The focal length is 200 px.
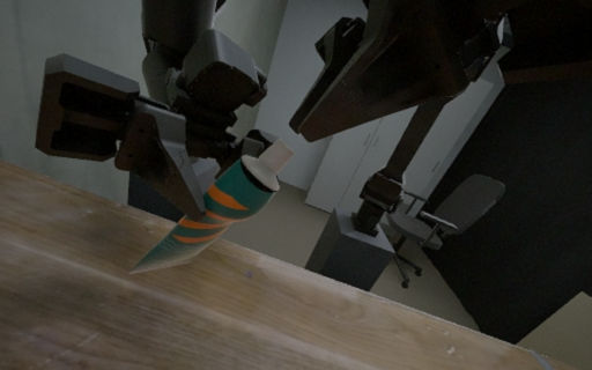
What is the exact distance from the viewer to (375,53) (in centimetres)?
9.6

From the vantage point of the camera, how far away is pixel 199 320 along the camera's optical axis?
0.672ft

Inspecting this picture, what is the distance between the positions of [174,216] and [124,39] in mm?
762

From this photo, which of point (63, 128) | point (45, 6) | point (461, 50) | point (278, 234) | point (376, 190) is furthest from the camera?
point (278, 234)

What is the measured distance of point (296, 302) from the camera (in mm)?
263

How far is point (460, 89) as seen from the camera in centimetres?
9.3

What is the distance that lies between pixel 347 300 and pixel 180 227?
256 millimetres

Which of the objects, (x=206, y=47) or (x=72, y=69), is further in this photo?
(x=206, y=47)

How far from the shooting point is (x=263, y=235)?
175.4 cm

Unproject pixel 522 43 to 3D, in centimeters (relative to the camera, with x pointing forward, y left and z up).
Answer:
(8.4, -9.4, 5.9)

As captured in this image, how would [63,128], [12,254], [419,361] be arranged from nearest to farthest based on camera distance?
[63,128] < [12,254] < [419,361]

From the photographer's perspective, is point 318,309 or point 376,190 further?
point 376,190

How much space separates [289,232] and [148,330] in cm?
177.3

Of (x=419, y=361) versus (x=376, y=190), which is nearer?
(x=419, y=361)

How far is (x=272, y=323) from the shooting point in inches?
9.00

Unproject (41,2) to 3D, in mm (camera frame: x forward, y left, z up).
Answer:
(528, 666, 476)

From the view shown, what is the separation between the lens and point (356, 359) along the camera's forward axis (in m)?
0.226

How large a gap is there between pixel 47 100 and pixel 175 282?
0.199 meters

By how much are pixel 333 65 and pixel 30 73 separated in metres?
0.887

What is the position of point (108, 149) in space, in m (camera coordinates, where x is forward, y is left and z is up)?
(0.152, 0.141, 0.026)

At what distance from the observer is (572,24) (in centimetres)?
7.0

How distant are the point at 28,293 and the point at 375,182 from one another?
506 millimetres

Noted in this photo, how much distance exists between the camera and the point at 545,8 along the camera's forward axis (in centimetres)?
7.2
